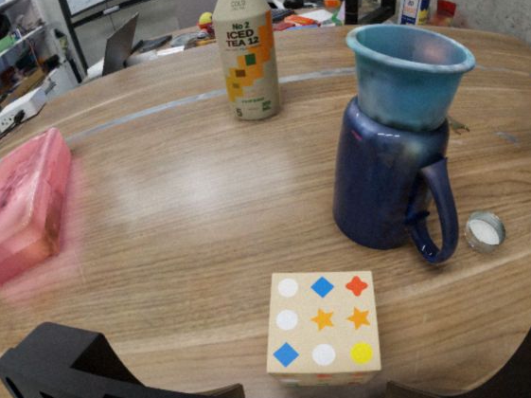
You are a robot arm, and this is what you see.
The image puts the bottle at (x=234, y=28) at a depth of 26.2 cm.
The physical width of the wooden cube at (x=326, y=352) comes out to 5.6 cm.
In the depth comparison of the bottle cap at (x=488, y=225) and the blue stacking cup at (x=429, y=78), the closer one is the blue stacking cup.
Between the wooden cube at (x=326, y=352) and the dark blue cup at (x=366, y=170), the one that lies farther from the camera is the dark blue cup.
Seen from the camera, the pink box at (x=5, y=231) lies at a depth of 20.2 cm.
